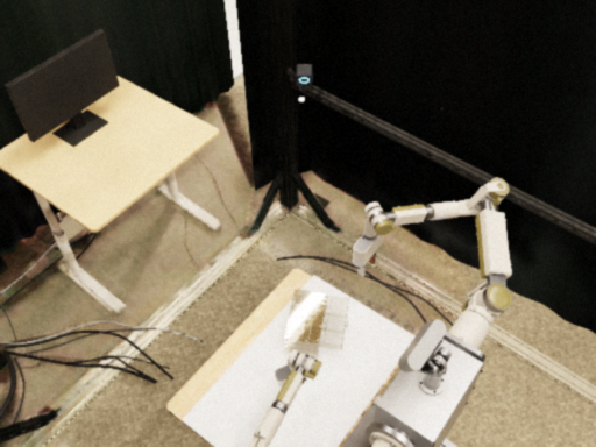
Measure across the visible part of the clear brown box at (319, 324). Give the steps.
Real size: about 22.1 cm
Opposite edges: (287, 319), (344, 328)
Size in the image = sqrt((344 - 287)^2 + (328 - 319)^2) = 58 px
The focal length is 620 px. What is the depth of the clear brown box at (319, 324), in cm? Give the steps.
Depth = focal length * real size / size in the image = 620 * 22.1 / 58 = 236.2 cm
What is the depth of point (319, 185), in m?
3.783
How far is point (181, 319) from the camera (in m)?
3.180
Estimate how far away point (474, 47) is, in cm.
252.2
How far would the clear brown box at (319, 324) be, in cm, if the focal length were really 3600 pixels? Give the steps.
Depth = focal length * real size / size in the image = 3600 * 22.1 / 58 = 1371.7 cm
